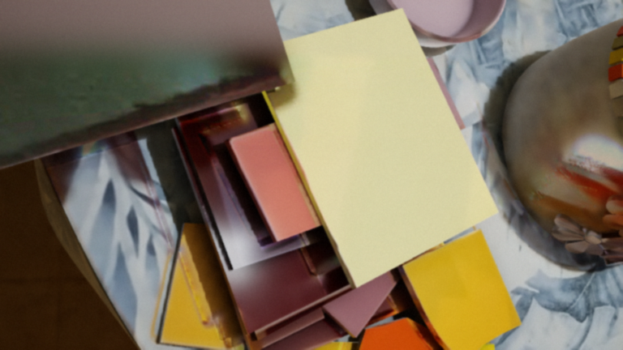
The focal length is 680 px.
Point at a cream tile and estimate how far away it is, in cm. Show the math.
Position in the image: (408, 172)
Edge pixels: (321, 30), (425, 251)
Size in pixels = sqrt((425 - 321)**2 + (251 - 30)**2) = 244 px
Physical size ~ 14.5 cm
Depth = focal length * physical size / size in pixels = 680 * 14.5 / 244 = 40.4 cm
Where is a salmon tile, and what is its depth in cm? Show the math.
Position in the image: (278, 171)
Edge pixels: (249, 131), (296, 234)
Size in pixels = sqrt((296 - 249)**2 + (234 - 131)**2) = 113 px
Physical size ~ 6.3 cm
Depth = focal length * physical size / size in pixels = 680 * 6.3 / 113 = 37.9 cm
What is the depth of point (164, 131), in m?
0.402
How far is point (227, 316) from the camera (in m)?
0.392
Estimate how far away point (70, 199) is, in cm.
37.5
